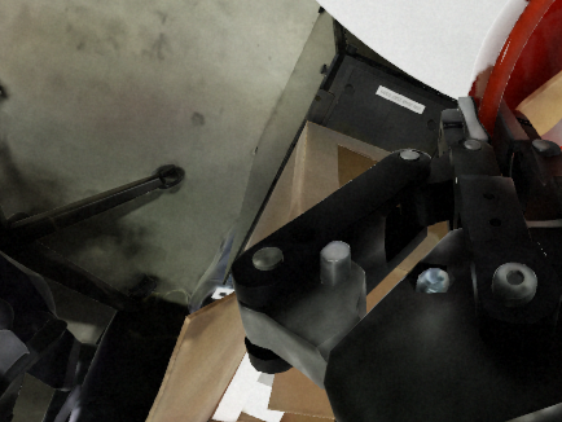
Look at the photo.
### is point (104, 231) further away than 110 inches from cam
Nope

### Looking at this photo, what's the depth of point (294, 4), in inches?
38.6 inches

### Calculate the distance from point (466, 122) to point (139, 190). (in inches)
44.5 inches

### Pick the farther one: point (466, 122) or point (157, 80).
Point (157, 80)

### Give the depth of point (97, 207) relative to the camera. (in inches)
48.0 inches

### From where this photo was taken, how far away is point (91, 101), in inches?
46.1 inches

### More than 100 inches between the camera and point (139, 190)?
Nope

